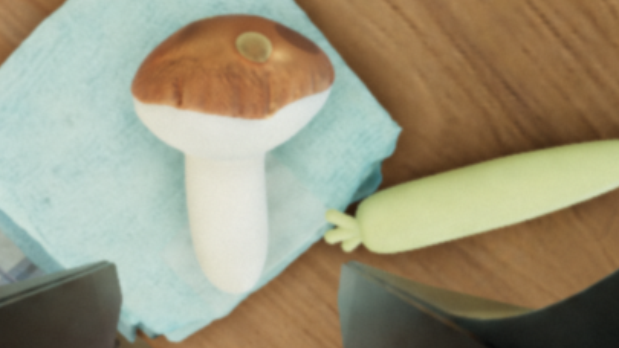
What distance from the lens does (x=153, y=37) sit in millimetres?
196

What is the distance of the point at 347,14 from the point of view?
20.7cm

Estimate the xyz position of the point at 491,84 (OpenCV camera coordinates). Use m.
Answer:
(0.057, -0.028, 0.215)

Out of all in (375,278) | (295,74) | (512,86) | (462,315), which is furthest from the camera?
(512,86)

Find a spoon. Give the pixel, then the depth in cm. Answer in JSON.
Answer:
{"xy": [466, 206], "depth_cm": 20.4}

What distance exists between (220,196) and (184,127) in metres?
0.025

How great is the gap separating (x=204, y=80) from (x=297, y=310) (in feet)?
0.319

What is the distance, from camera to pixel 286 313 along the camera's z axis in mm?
223

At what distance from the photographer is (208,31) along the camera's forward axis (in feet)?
0.544

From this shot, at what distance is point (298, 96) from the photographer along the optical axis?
0.547ft

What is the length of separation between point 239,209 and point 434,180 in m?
0.064

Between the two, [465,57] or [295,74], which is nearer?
[295,74]

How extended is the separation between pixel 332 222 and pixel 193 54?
7.4cm

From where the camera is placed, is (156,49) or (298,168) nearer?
(156,49)

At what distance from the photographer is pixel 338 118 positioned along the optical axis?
0.205 metres

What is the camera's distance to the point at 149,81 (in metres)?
0.165

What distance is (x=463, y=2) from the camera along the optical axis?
20.9 centimetres

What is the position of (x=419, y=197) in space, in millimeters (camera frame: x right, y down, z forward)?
(33, 7, 204)
